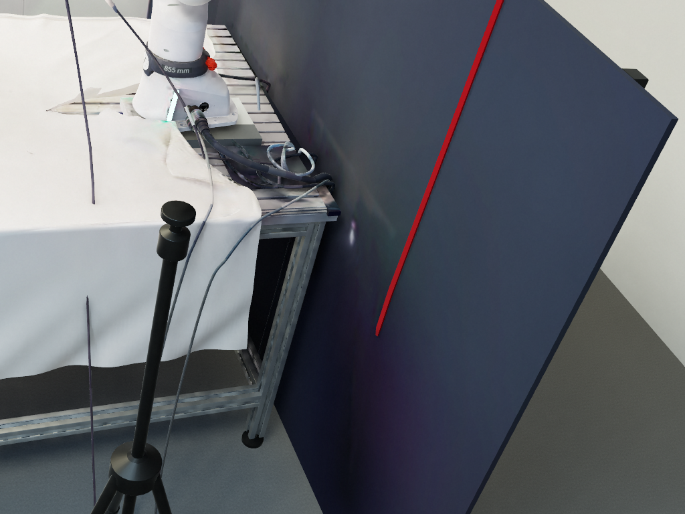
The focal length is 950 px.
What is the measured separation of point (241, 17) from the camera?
2438 mm

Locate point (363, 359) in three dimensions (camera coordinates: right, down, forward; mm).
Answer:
(44, 212, 1963)

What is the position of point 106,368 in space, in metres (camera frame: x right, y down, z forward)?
(-0.615, 0.289, 2.467)

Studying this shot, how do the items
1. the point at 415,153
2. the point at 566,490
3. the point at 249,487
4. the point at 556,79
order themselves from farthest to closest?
the point at 566,490
the point at 249,487
the point at 415,153
the point at 556,79

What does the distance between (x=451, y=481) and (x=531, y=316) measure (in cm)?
40.1

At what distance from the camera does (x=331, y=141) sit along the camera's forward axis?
79.70 inches

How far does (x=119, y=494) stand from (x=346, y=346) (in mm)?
576

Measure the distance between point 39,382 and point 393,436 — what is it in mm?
1000

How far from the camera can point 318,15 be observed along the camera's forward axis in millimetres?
2039

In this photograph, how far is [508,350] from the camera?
151.0cm

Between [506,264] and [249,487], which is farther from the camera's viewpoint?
[249,487]

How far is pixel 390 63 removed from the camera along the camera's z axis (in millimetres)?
1779

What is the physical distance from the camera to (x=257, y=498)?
2.27 meters

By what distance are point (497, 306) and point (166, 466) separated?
108.7cm

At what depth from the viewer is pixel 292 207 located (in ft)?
6.29

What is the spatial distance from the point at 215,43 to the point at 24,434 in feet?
3.44

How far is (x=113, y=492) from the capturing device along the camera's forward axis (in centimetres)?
148.1

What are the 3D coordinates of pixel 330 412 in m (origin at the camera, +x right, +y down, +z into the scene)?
(-0.026, 0.348, 2.125)

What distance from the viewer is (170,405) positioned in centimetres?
217.2

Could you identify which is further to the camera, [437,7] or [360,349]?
[360,349]

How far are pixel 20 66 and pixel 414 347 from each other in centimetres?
106.9

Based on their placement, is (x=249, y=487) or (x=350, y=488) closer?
(x=350, y=488)

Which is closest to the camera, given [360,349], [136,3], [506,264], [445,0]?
[506,264]
